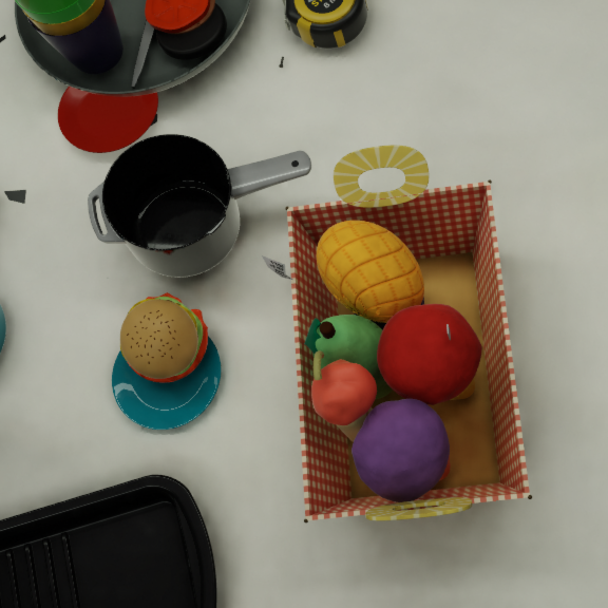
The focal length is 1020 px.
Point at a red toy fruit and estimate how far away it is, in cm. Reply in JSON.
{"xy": [426, 348], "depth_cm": 75.7}
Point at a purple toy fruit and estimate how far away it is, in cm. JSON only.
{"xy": [414, 454], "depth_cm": 75.9}
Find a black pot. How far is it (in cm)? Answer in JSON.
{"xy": [165, 196], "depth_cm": 97.8}
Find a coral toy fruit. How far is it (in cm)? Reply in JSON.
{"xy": [333, 400], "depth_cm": 76.1}
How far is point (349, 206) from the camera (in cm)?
86.1
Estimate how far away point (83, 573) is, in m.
0.89
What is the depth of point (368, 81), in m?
1.00
